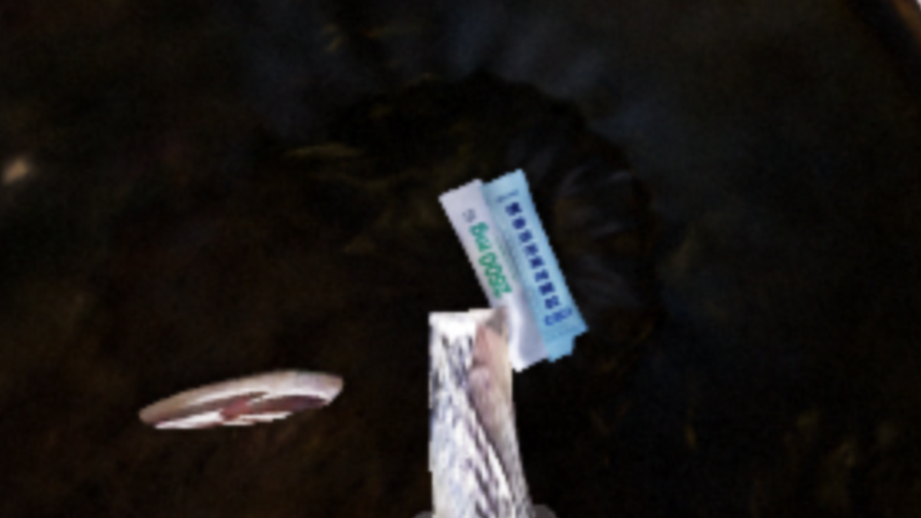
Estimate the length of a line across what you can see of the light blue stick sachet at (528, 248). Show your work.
Actual size ≈ 9.8 cm
Edge pixels: (500, 179), (571, 350)
Size in pixels = √((571 - 500)² + (350 - 179)²) = 185 px
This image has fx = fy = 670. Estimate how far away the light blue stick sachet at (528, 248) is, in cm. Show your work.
Distance from the camera = focal length × actual size / size in pixels = 670 × 9.8 / 185 = 35.5 cm
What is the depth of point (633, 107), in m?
0.28
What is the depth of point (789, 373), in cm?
24.9
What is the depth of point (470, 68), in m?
0.30
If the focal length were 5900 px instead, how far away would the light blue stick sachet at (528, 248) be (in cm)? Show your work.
Distance from the camera = focal length × actual size / size in pixels = 5900 × 9.8 / 185 = 312.5 cm
